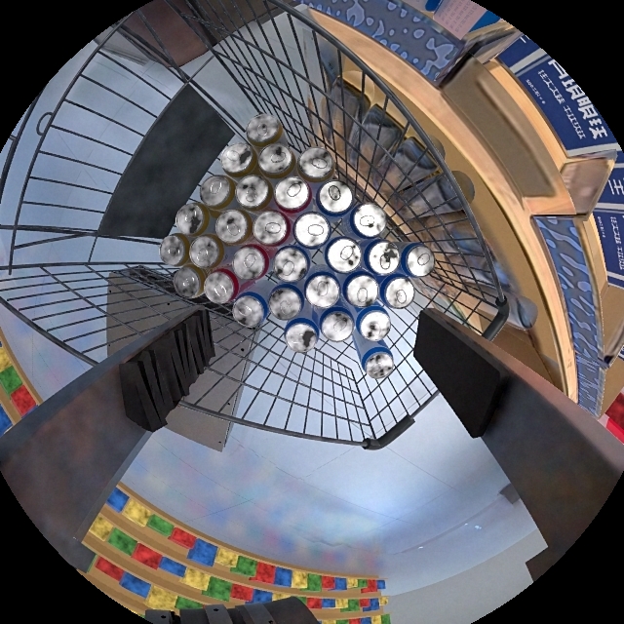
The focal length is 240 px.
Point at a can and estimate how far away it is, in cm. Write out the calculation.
Position in the image: (246, 309)
Edges: (244, 291), (268, 315)
Size in the image = √((268 − 244)² + (315 − 291)²) = 34 px
Real size ≈ 5.9 cm
Depth = focal length × real size / size in the image = 240 × 5.9 / 34 = 41.6 cm
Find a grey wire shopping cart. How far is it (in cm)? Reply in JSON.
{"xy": [173, 166], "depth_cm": 29.5}
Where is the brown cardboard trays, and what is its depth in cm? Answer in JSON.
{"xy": [522, 138], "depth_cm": 10.2}
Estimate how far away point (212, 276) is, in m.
0.388
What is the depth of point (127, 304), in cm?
58.3
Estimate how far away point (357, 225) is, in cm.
36.1
